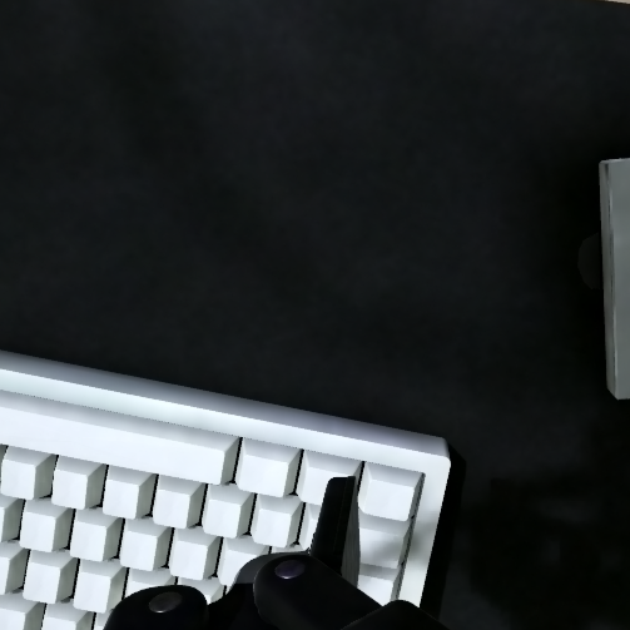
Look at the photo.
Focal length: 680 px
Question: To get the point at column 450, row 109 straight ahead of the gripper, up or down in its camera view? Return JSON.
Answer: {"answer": "up"}

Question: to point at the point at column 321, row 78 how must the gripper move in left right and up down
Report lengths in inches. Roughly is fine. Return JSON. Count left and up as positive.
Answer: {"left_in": 2, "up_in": 4}

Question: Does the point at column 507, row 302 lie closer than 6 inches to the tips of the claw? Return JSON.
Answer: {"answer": true}

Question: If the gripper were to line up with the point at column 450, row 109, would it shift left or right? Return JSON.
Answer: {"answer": "left"}

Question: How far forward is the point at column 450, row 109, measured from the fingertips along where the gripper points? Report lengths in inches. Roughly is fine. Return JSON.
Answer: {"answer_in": 4}

